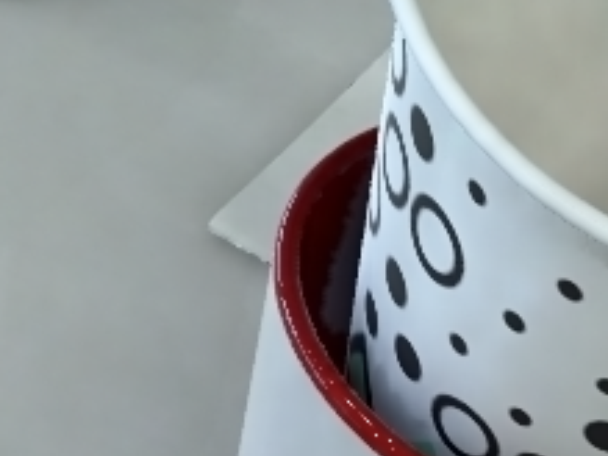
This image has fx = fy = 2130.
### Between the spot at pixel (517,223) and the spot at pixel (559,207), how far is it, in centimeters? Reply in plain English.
About 1.3 centimetres, straight-line.

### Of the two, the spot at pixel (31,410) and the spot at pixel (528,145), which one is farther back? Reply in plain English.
The spot at pixel (31,410) is further away.

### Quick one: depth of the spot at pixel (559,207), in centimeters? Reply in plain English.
I'd say 22.1 centimetres.

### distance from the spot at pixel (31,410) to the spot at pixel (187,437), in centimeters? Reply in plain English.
Roughly 3.1 centimetres in a straight line.

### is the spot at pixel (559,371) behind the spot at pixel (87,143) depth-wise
no

